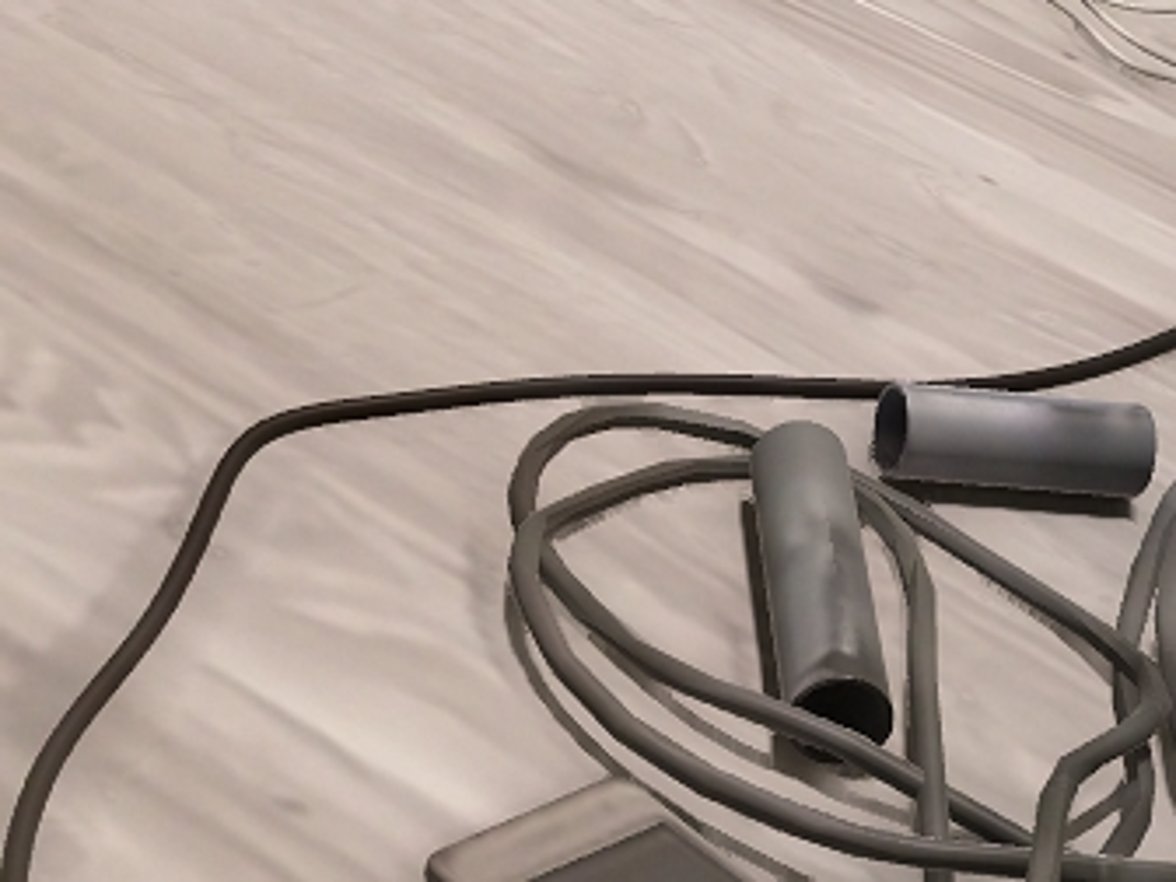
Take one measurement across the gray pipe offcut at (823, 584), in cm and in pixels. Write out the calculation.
Actual size ≈ 2.9 cm
Endpoints: (766, 594), (867, 577)
Size in the image = sqrt((867 - 766)^2 + (594 - 577)^2) = 102 px
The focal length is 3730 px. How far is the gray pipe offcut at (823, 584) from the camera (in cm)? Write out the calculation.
Depth = focal length * actual size / size in the image = 3730 * 2.9 / 102 = 106.0 cm
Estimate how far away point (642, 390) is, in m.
1.174
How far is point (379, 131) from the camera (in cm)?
129.9
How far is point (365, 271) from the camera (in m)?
1.211
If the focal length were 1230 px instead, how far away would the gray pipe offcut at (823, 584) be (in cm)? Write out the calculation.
Depth = focal length * actual size / size in the image = 1230 * 2.9 / 102 = 35.0 cm
